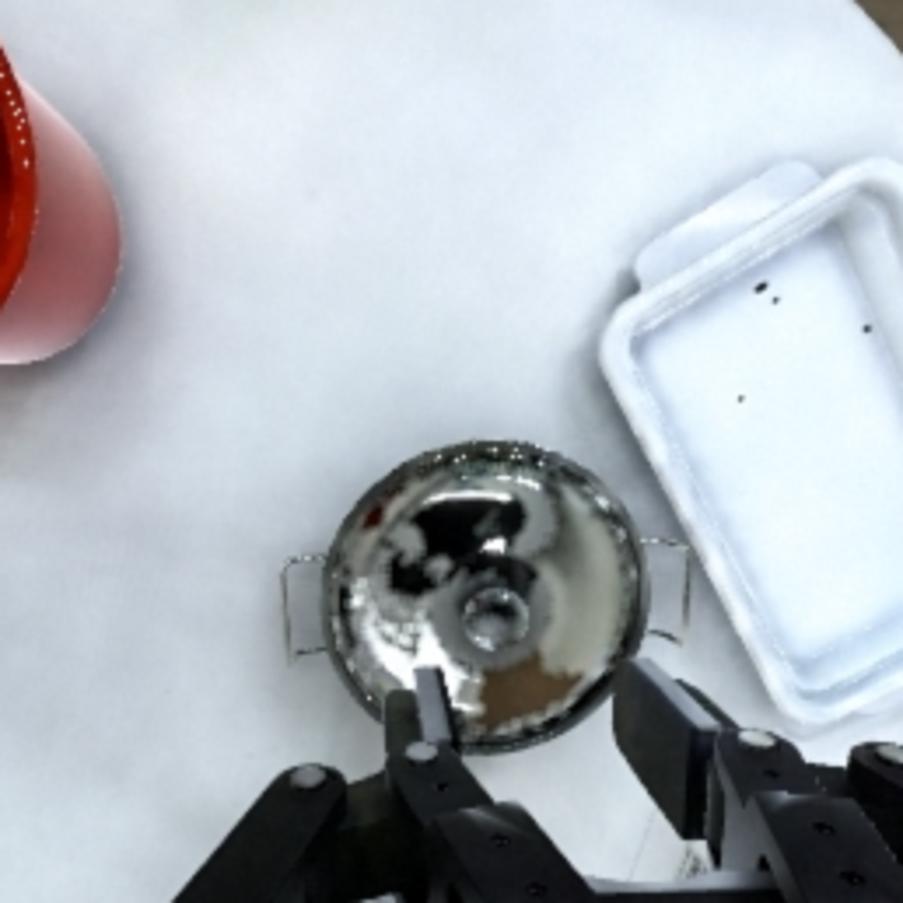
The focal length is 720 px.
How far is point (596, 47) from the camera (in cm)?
21.5
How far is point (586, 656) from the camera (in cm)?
21.8
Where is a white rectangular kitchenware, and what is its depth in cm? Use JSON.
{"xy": [806, 323], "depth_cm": 23.4}
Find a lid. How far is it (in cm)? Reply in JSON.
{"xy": [512, 544], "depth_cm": 20.7}
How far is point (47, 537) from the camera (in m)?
0.249
